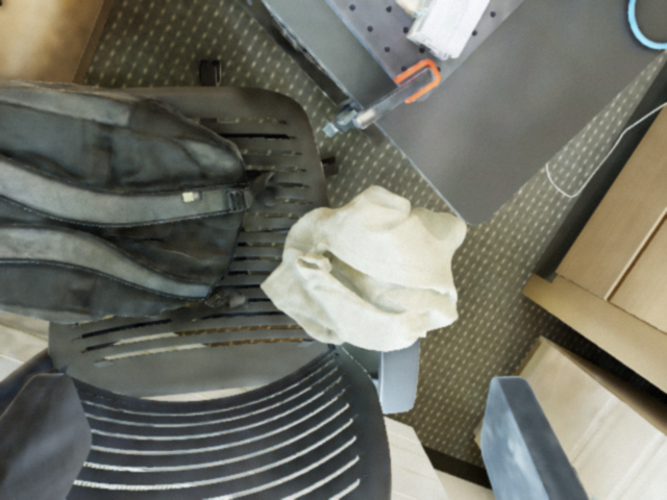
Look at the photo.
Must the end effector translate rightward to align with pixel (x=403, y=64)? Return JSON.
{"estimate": true}
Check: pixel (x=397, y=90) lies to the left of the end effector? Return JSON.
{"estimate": false}
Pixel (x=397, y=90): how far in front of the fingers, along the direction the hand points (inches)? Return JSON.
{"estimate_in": 16}
